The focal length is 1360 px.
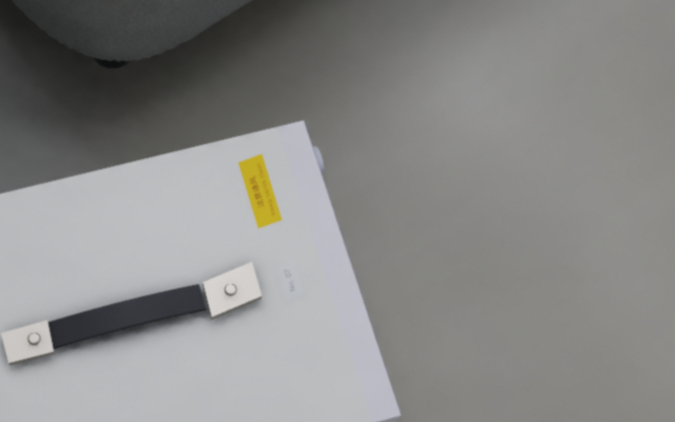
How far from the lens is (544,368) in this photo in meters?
1.21

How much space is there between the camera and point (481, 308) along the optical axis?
4.016 feet

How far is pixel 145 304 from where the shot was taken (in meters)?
1.00

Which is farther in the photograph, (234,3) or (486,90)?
(486,90)

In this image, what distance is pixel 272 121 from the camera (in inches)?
49.73

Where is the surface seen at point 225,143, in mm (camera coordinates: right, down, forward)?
(-88, -53, 1063)

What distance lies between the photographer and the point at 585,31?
4.380 feet

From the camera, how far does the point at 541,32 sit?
1.33m

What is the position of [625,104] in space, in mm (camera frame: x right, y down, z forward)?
(273, -100, 1312)

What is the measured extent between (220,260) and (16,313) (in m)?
0.16

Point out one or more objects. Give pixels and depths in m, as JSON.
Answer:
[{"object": "power supply", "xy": [247, 364], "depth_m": 1.004}]

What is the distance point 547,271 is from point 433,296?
0.11 meters

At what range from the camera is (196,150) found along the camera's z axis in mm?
1058

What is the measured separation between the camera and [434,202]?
1.25 m

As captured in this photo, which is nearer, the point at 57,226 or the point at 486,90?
the point at 57,226

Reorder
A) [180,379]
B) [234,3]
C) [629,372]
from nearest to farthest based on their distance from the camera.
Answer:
[180,379], [234,3], [629,372]

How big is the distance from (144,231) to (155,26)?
0.566ft

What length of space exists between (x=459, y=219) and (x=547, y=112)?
0.14 meters
